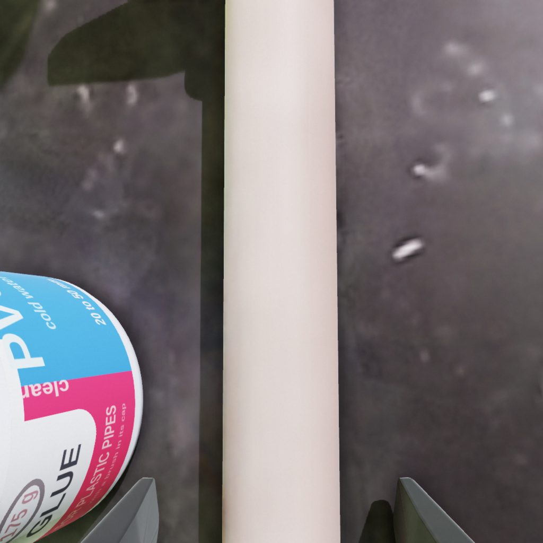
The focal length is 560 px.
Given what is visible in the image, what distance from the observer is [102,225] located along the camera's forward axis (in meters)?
0.17

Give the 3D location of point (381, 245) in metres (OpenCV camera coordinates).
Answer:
(0.028, -0.007, 0.142)

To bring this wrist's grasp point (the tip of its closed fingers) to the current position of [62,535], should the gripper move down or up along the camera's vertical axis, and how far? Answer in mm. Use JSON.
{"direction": "down", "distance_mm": 25}

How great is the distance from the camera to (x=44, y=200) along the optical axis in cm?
17.5

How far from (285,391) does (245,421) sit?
0.035ft

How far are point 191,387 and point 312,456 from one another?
2.00 inches

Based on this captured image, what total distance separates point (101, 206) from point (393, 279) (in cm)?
8.9

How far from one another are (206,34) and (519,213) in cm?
10.0

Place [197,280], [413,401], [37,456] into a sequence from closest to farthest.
[37,456] < [413,401] < [197,280]

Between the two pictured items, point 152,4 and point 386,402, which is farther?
point 152,4

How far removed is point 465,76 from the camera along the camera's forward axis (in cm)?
14.0

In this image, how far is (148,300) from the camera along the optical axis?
0.527 ft

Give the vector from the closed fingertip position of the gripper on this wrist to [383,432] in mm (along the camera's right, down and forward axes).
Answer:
(27, -12, 10)

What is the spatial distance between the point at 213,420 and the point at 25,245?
8.2 centimetres

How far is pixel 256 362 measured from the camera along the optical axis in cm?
11.5

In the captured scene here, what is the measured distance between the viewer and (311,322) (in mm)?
116

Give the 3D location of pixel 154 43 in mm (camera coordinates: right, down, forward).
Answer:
(-35, -69, 168)

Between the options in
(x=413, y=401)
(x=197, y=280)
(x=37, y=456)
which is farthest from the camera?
(x=197, y=280)

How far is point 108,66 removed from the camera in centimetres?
17.2

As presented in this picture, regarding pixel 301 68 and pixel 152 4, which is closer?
pixel 301 68

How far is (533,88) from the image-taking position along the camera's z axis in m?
0.13

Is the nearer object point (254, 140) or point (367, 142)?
point (254, 140)

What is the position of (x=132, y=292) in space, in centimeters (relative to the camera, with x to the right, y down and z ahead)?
(-4.0, 0.6, 16.2)

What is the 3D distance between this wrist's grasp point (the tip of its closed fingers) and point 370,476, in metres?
0.03

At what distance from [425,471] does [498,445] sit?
0.71 inches

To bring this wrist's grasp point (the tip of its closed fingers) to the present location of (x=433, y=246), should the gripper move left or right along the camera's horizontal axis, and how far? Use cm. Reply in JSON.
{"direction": "right", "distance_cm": 3.9}

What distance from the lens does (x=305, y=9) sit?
122mm
